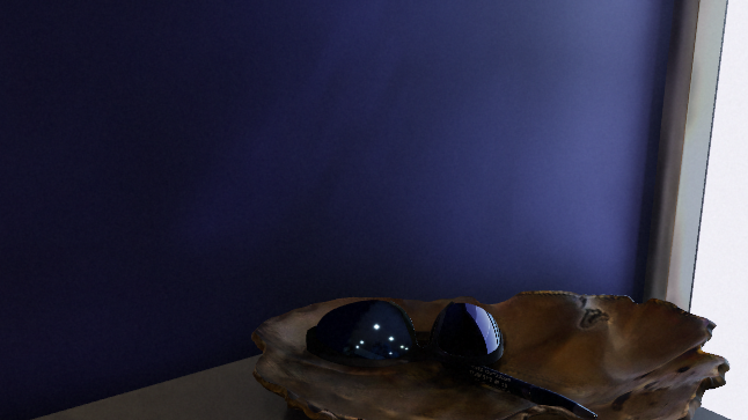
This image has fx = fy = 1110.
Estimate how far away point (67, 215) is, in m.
0.733
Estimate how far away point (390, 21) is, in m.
0.861
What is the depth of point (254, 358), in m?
0.820
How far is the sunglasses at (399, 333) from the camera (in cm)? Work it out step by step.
Real span ≈ 13.4 cm
Edge pixels: (306, 333), (501, 333)
Span in the image = 501 - 306 = 195 px
Distance = focal length × real span / span in the image = 1110 × 13.4 / 195 = 76.3 cm
